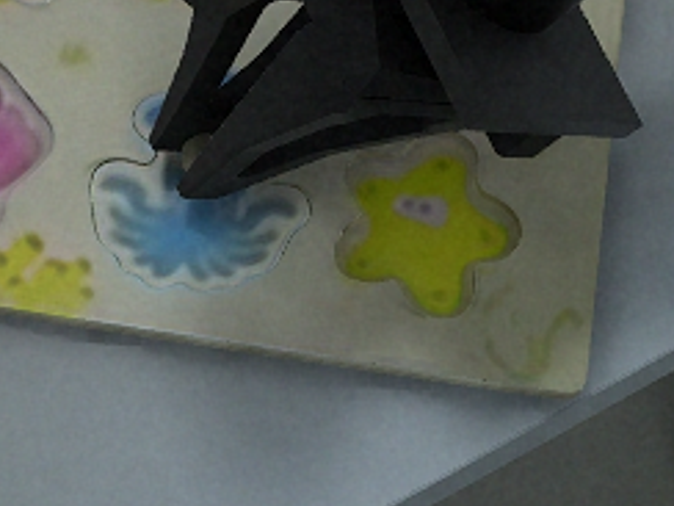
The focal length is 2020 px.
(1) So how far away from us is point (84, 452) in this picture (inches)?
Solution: It's 19.5 inches away.
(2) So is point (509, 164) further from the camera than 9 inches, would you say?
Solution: yes
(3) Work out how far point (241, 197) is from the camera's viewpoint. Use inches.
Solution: The camera is 20.2 inches from point (241, 197).
